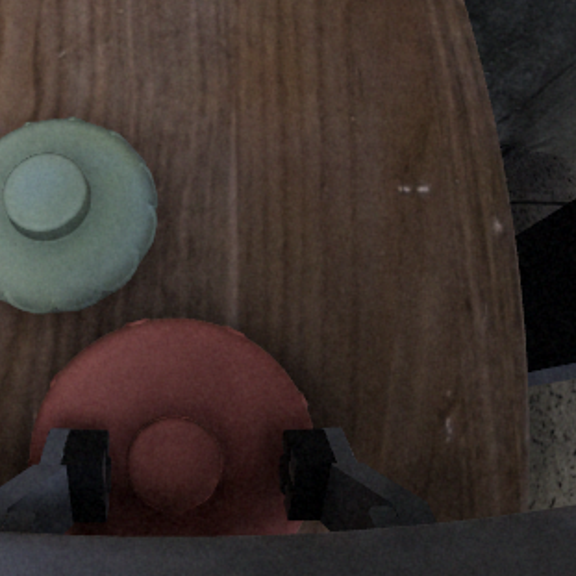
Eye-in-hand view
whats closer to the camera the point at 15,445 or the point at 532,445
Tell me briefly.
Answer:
The point at 15,445, it seems.
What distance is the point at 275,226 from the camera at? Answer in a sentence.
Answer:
That's 199 millimeters.
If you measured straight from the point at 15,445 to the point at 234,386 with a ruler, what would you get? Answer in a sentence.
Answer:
They're about 72 millimeters apart.
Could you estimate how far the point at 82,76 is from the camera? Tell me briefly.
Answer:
About 200 millimeters from the camera.
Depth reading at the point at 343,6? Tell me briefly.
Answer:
230 millimeters.
